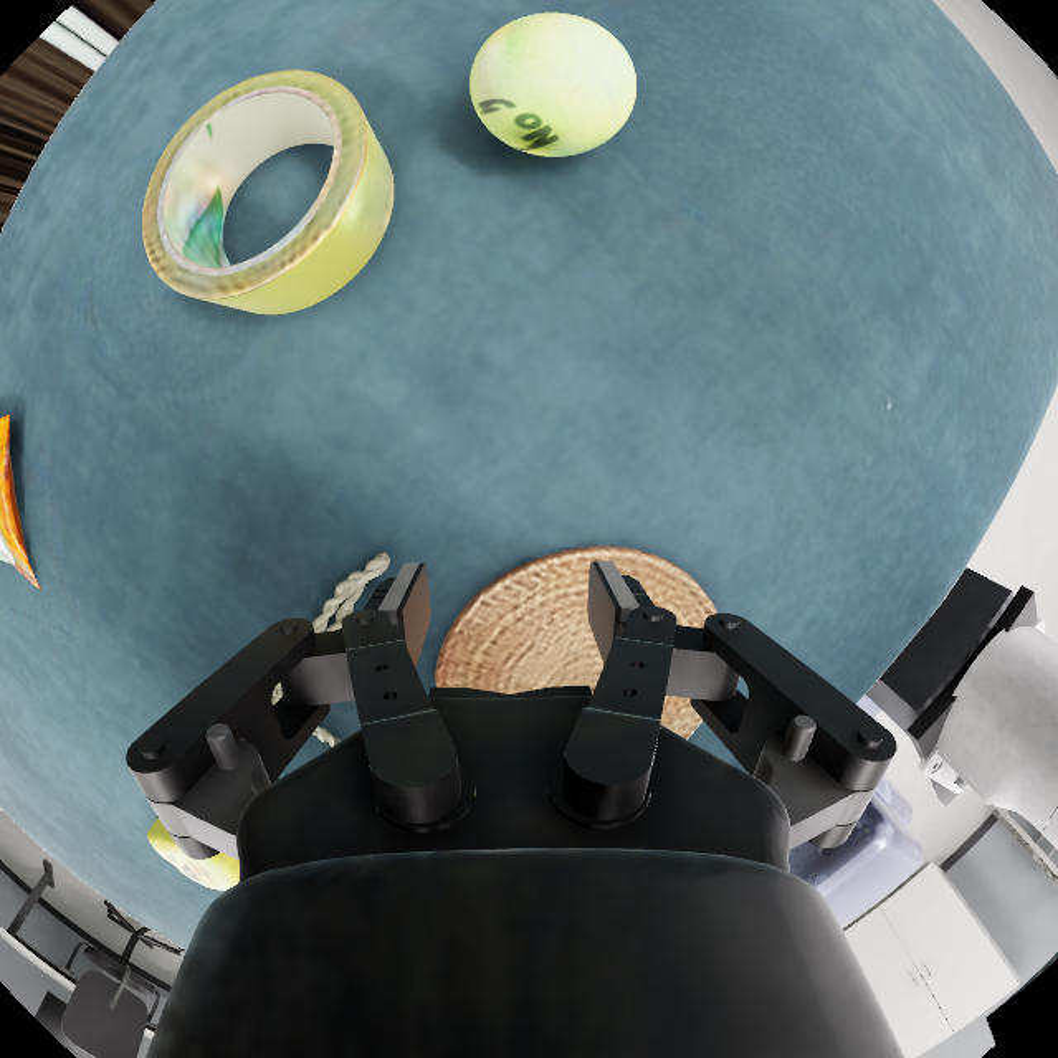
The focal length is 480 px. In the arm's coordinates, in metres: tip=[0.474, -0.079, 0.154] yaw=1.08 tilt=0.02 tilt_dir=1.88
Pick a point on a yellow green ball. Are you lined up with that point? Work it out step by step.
Yellow green ball: at (566, 68)
Spot straight below the gripper: (506, 533)
Error right in the picture: about 0.018 m
Error up in the picture: about 0.181 m
Picture right, in the arm's axes = (cos(yaw), sin(yaw)) = (cos(1.08), sin(1.08)) = (0.471, 0.882)
Picture up, in the arm's axes = (-sin(yaw), cos(yaw)) = (-0.882, 0.471)
Move = error right * picture right + error up * picture up = 0.018 * (0.471, 0.882) + 0.181 * (-0.882, 0.471) = (-0.151, 0.101) m
Target = tip + move = (0.474, -0.079) + (-0.151, 0.101) = (0.323, 0.022) m
Length of the move = sqrt((-0.151)^2 + 0.101^2) = 0.182 m
Lined up (within 0.02 m)? 0.182 >= 0.02, so no
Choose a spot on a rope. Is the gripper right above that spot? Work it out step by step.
Rope: at (376, 566)
Spot straight below the gripper: (506, 533)
Error right in the picture: about -0.060 m
Error up in the picture: about -0.013 m
Picture right, in the arm's axes = (cos(yaw), sin(yaw)) = (cos(1.08), sin(1.08)) = (0.471, 0.882)
Picture up, in the arm's axes = (-sin(yaw), cos(yaw)) = (-0.882, 0.471)
Move = error right * picture right + error up * picture up = -0.060 * (0.471, 0.882) + (-0.013) * (-0.882, 0.471) = (-0.017, -0.059) m
Target = tip + move = (0.474, -0.079) + (-0.017, -0.059) = (0.457, -0.138) m
Length of the move = sqrt((-0.017)^2 + (-0.059)^2) = 0.061 m
Lined up (within 0.02 m)? 0.061 >= 0.02, so no
